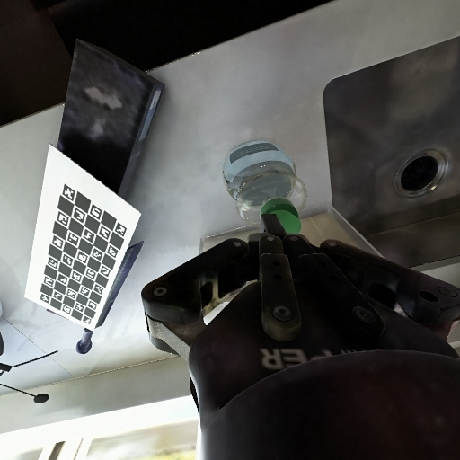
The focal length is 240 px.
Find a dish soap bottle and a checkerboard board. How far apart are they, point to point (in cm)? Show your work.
Dish soap bottle: pixel (252, 187), depth ≈ 20.8 cm
Checkerboard board: pixel (93, 264), depth ≈ 37.1 cm
Offset in the image plane ≈ 25.0 cm
Depth offset = 37.1 − 20.8 = 16.3 cm
Total distance = √(offset in the image plane² + depth offset²) = √(25.0² + 16.3²) = 29.8 cm
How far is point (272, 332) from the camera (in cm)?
7.0
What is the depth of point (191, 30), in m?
0.96
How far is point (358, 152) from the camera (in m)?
0.54
